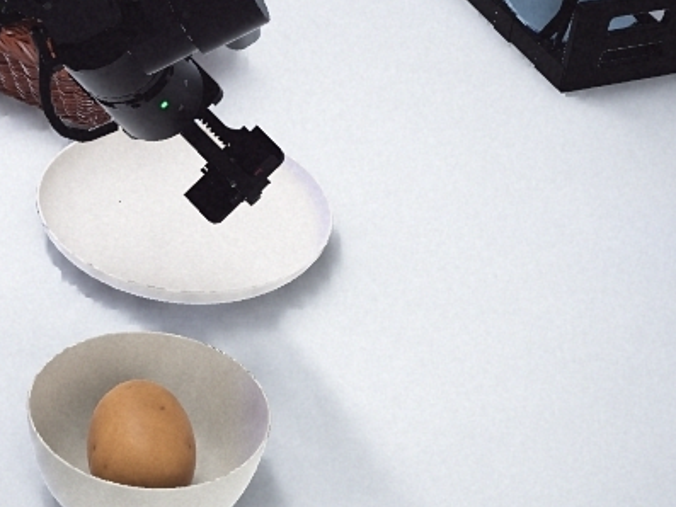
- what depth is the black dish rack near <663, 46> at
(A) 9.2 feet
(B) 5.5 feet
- B
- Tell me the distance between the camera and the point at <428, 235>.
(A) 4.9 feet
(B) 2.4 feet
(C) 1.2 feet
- A
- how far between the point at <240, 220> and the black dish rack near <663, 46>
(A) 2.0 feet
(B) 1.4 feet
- B
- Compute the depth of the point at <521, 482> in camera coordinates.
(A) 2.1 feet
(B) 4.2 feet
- B
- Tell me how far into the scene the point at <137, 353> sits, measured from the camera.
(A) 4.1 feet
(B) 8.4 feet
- A
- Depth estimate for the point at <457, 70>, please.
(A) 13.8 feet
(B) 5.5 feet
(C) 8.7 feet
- B
